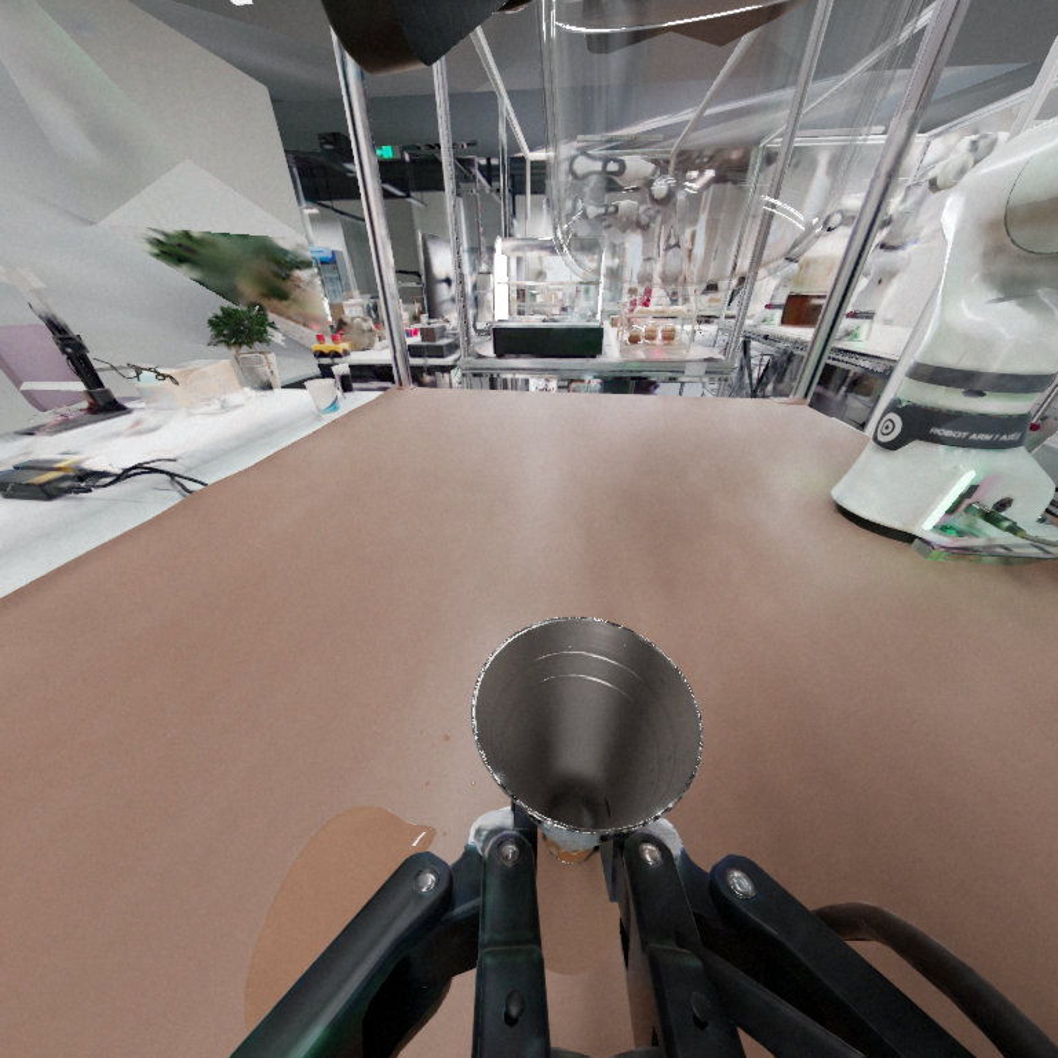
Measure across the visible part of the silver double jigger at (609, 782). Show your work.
Actual span ~ 3.5 cm
Edges: (521, 809), (702, 754)
Span in the image = sqrt((702 - 521)**2 + (809 - 754)**2) = 189 px
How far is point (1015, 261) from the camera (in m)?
0.372
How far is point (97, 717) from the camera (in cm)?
27.6
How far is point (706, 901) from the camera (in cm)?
8.4
